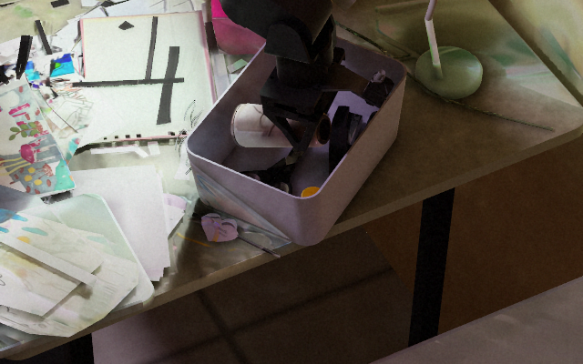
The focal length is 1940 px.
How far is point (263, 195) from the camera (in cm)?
218.6
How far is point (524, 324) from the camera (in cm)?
209.9
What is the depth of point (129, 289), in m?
2.16
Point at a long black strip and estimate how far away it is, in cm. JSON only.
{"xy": [182, 78], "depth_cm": 241.7}
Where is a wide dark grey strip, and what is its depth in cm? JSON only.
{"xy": [165, 92], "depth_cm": 240.0}
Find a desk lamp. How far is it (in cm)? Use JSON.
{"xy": [439, 74], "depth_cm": 240.7}
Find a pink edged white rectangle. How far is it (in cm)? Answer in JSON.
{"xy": [110, 50], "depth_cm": 245.2}
